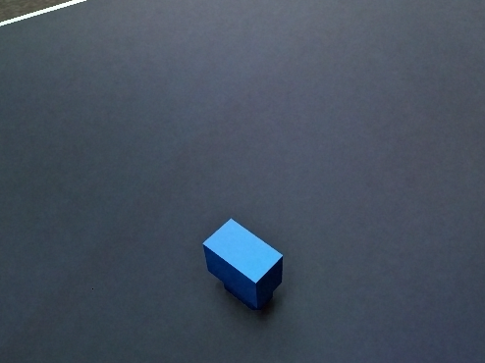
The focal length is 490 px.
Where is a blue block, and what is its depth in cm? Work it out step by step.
Position in the image: (247, 263)
Edges: (209, 237), (275, 289)
Span in pixels = sqrt((275 - 209)^2 + (289 - 237)^2) = 84 px
True span ≈ 2.6 cm
Distance from the camera = focal length * true span / span in pixels = 490 * 2.6 / 84 = 15.2 cm
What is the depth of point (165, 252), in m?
0.172
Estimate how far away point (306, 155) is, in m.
0.205
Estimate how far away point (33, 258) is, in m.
0.168
